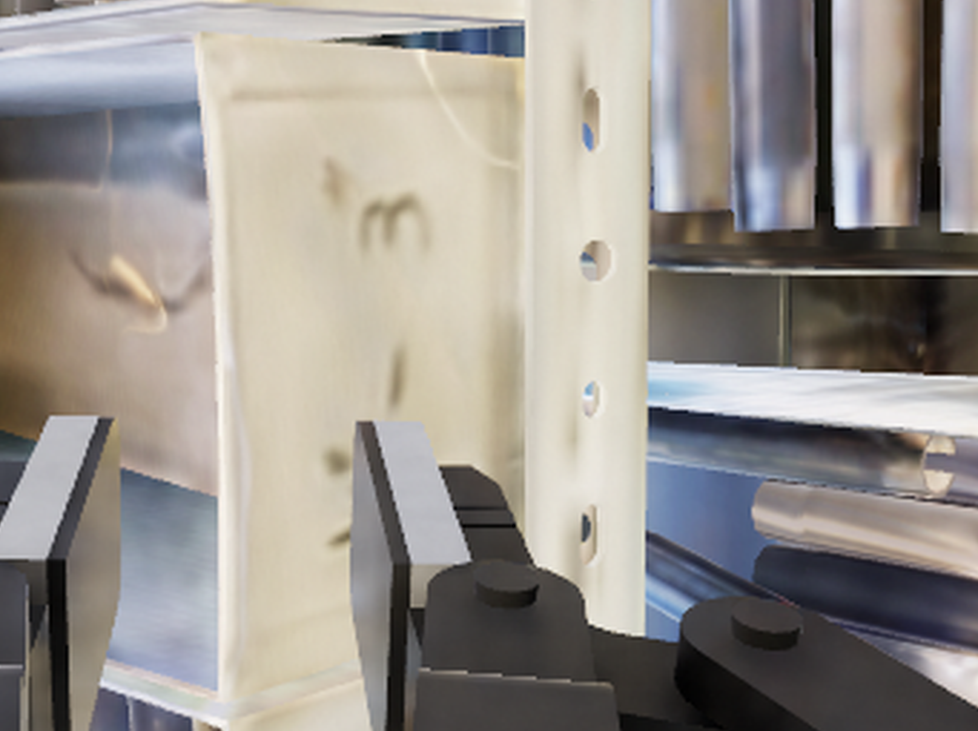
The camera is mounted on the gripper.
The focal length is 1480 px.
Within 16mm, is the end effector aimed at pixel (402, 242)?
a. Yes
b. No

b

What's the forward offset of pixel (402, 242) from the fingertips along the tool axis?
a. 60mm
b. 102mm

b

